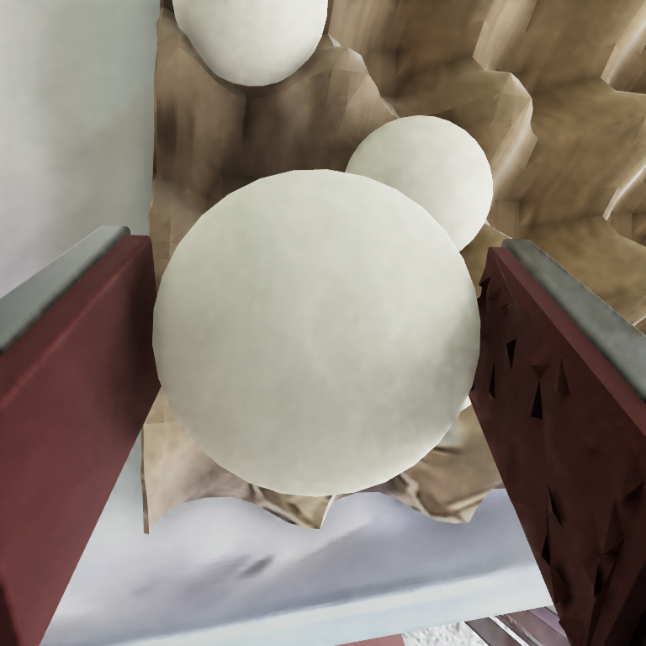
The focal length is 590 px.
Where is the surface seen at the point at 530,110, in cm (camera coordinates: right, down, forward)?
(6.1, -6.2, 17.3)

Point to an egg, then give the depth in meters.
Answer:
(297,385), 0.056 meters

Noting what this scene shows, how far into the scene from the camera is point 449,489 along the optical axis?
181 mm

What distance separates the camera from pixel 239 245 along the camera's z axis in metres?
0.060

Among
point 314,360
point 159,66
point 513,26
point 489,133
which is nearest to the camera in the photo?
point 314,360

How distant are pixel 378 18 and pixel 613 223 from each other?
0.116 meters

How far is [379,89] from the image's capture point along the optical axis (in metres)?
0.205

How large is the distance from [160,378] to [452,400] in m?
0.034

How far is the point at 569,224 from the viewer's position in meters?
0.206

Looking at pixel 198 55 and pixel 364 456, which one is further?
pixel 198 55

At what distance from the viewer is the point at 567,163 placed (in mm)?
197

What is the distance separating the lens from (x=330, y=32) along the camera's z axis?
0.182m

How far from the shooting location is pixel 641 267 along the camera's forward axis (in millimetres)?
176

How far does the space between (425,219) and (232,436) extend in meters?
0.032

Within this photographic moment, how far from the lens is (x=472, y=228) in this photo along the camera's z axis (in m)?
0.157

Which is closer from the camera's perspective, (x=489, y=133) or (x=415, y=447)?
(x=415, y=447)

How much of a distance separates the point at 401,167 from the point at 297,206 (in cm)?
9.4

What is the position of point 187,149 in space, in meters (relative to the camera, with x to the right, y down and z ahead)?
(-0.039, -0.050, 0.170)
